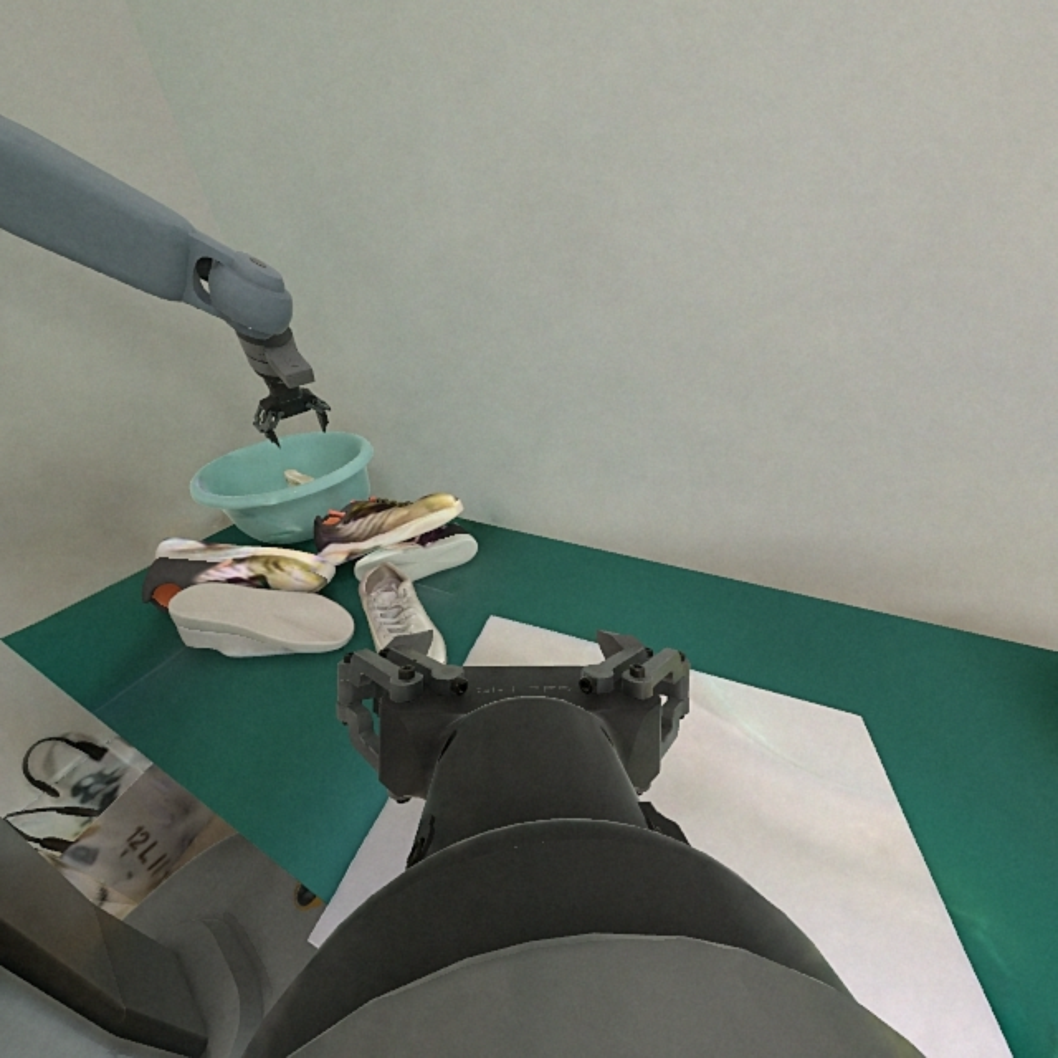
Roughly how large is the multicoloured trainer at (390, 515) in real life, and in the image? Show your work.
True size ≈ 27.0 cm
Endpoints: (314, 543), (449, 494)
Size in pixels = √((449 - 314)² + (543 - 494)²) = 144 px
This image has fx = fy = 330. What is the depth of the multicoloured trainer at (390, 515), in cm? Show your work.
Depth = focal length · true size / size in pixels = 330 · 27.0 / 144 = 61.9 cm
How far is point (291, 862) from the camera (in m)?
0.329
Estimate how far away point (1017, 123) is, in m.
0.376
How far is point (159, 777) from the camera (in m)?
0.819
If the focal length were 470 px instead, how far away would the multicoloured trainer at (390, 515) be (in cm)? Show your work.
Depth = focal length · true size / size in pixels = 470 · 27.0 / 144 = 88.1 cm
